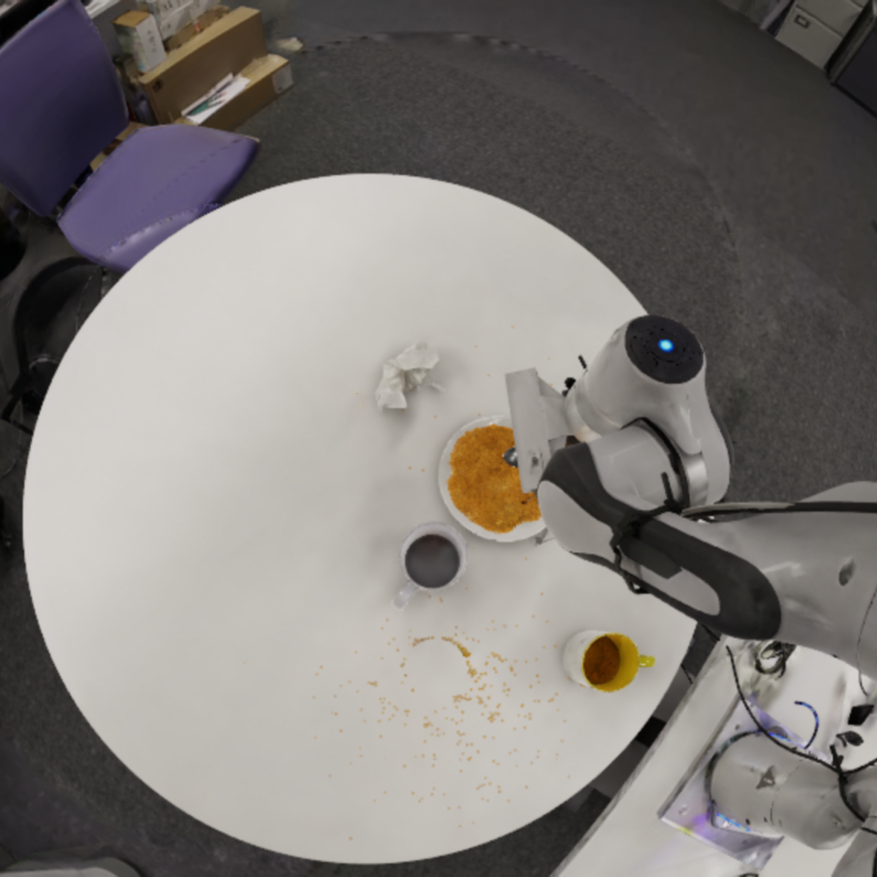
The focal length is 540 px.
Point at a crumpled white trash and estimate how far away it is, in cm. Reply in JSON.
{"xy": [407, 367], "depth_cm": 78.8}
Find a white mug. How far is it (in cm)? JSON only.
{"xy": [621, 661], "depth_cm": 70.4}
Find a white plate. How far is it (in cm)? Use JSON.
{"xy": [478, 530], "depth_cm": 75.5}
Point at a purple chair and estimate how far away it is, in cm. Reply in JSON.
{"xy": [181, 171], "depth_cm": 110.6}
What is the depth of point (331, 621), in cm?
70.2
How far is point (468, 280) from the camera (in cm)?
89.5
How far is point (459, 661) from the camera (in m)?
0.712
